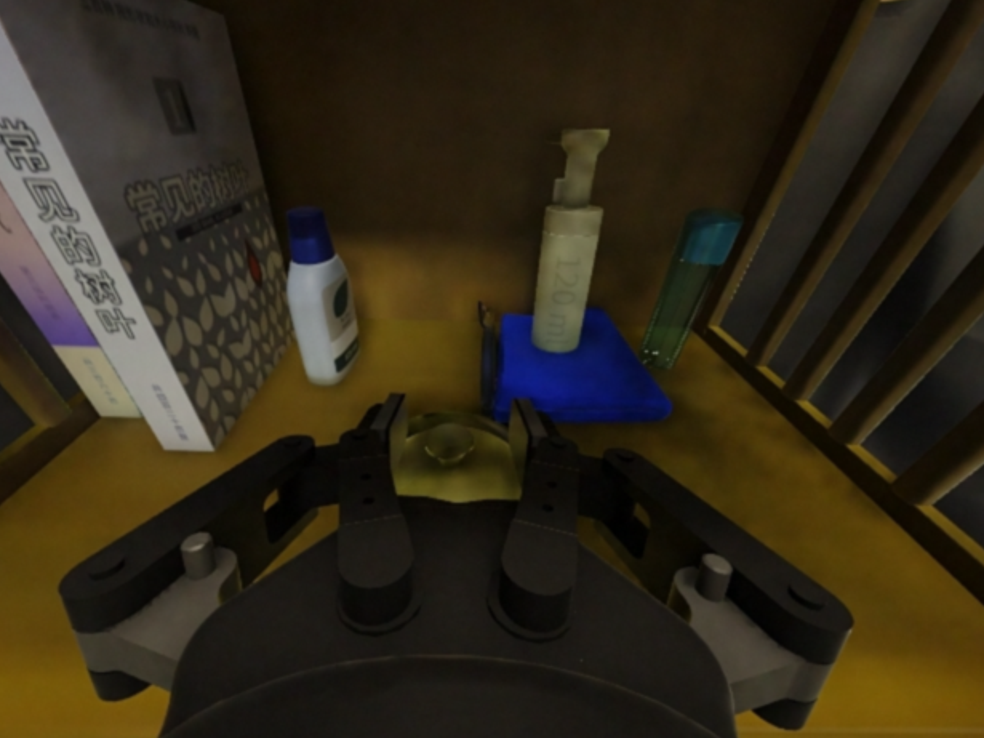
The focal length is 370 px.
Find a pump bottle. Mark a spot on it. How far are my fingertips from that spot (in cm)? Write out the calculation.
Where the fingertips would meet: pixel (458, 423), depth ≈ 15.6 cm
Pump bottle: pixel (551, 309), depth ≈ 33.3 cm
Forward = object depth − fingertip depth = 33.3 − 15.6 = 17.7 cm
Right of the fingertips ≈ 8.4 cm
Down from the fingertips ≈ -7.6 cm
Total distance = √(forward² + right² + down²) = √(17.7² + 8.4² + (-7.6)²) = 21.0 cm
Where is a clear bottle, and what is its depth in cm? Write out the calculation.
Pixel: (682, 282)
Opposite edges: (647, 366), (695, 262)
Size in pixels = √((695 − 647)² + (366 − 262)²) = 115 px
True size ≈ 10.2 cm
Distance from the camera = focal length × true size / size in pixels = 370 × 10.2 / 115 = 32.8 cm
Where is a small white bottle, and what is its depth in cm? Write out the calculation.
Pixel: (333, 344)
Opposite edges: (314, 264), (333, 385)
Size in pixels = √((333 − 314)² + (385 − 264)²) = 122 px
True size ≈ 10.2 cm
Distance from the camera = focal length × true size / size in pixels = 370 × 10.2 / 122 = 30.9 cm
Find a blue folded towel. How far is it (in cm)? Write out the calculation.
Pixel: (623, 383)
Opposite edges: (482, 361), (639, 361)
Size in pixels = 639 − 482 = 157 px
True size ≈ 13.7 cm
Distance from the camera = focal length × true size / size in pixels = 370 × 13.7 / 157 = 32.3 cm
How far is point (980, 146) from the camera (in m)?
0.199
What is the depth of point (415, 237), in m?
0.372
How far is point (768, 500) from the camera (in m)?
0.239
